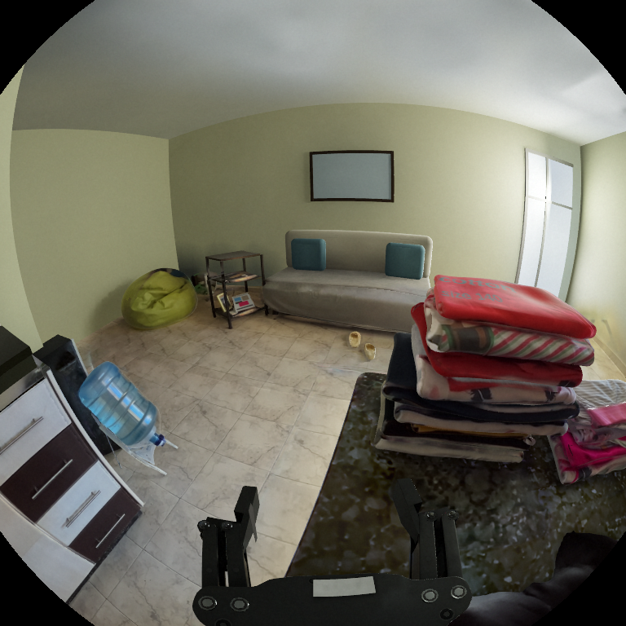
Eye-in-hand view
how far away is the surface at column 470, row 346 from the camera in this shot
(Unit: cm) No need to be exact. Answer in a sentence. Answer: The image puts the surface at column 470, row 346 at a depth of 22 cm.
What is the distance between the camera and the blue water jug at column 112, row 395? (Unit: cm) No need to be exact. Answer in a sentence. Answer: From the lens, the blue water jug at column 112, row 395 is about 90 cm away.
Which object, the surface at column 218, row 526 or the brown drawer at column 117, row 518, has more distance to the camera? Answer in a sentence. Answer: Checking the surface at column 218, row 526 against the brown drawer at column 117, row 518, the farther from the camera turns out to be the brown drawer at column 117, row 518.
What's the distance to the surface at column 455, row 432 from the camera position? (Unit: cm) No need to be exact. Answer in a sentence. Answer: Seen from the camera, the surface at column 455, row 432 lies at a depth of 28 cm.
